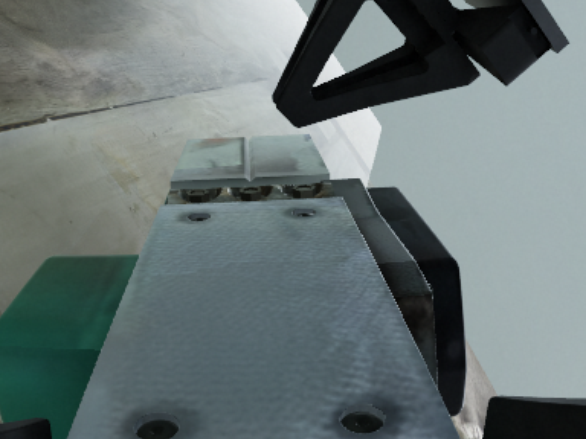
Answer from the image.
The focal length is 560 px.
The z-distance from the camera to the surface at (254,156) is 293mm.
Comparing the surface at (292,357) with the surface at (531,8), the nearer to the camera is the surface at (292,357).
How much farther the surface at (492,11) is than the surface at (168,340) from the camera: 49mm.
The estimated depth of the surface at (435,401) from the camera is 109mm.
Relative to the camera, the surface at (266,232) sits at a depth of 195mm.
